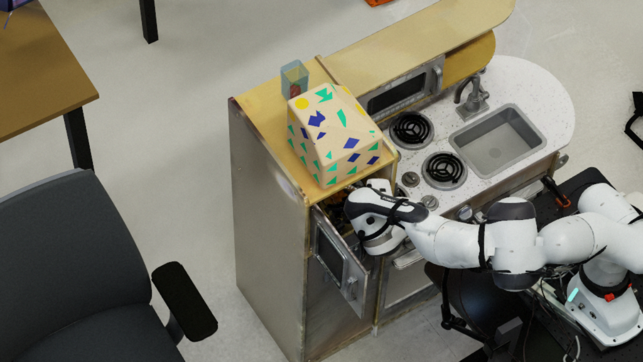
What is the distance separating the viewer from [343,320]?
4.287 m

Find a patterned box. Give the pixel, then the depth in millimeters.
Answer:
(329, 156), 3501 millimeters

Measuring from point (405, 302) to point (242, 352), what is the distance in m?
0.534

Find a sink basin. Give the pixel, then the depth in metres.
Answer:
(515, 130), 4.333 metres

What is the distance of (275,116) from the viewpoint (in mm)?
3716

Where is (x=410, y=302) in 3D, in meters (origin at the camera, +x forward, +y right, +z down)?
(4.483, 0.280, 0.382)

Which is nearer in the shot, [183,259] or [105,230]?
[105,230]

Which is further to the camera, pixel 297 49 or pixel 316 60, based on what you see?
pixel 297 49

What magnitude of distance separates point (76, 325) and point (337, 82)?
1.015 metres

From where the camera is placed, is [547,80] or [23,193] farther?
[547,80]

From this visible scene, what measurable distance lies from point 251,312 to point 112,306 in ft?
2.109

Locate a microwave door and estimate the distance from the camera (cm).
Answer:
[395,95], 392.0 cm

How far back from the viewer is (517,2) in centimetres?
526.5

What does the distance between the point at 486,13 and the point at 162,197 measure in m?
1.379

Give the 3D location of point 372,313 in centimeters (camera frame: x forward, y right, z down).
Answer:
(437.5, 15.7, 40.6)

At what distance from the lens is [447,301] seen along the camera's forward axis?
3.580 meters

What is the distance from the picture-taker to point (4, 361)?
3.868 meters

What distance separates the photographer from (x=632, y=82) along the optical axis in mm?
5076

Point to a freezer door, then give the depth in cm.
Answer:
[325, 237], 362.0 cm

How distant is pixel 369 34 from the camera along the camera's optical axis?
5163 millimetres

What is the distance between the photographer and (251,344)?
14.675 feet
